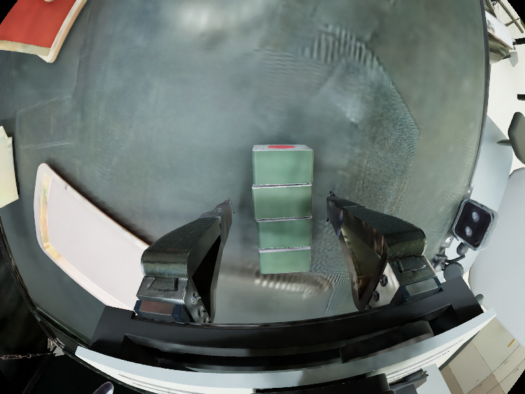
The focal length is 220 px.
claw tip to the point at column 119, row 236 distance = 17 cm.
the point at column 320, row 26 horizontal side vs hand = Right.
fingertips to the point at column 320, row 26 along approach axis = 5 cm.
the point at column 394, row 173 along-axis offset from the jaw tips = 2 cm.
